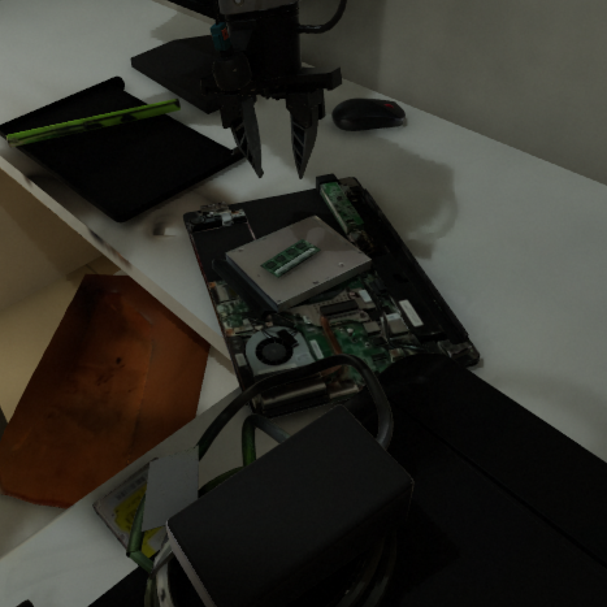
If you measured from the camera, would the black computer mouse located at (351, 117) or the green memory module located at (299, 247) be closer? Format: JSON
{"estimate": "green memory module"}
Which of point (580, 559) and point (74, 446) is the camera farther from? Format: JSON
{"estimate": "point (74, 446)"}
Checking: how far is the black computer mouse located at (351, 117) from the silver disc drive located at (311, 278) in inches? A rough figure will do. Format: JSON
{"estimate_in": 15}
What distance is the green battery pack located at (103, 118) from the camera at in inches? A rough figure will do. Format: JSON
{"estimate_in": 40}
